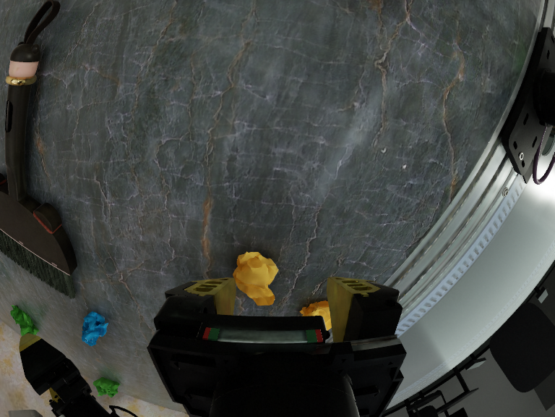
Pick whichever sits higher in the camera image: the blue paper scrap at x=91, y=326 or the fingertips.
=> In the camera image, the fingertips appear higher than the blue paper scrap at x=91, y=326.
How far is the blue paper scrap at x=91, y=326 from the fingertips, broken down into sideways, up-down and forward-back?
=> The end effector reaches the blue paper scrap at x=91, y=326 with its fingertips after moving 228 millimeters to the left, 93 millimeters down and 6 millimeters forward.
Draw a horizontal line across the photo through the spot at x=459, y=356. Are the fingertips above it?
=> Yes.
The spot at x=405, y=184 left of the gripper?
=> No.
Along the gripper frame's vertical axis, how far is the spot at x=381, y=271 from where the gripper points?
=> The up/down move of the end effector in its own frame that lines it up with the spot at x=381, y=271 is 18 millimeters down.
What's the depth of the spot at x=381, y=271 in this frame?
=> The distance between the camera and the spot at x=381, y=271 comes out to 217 millimeters.
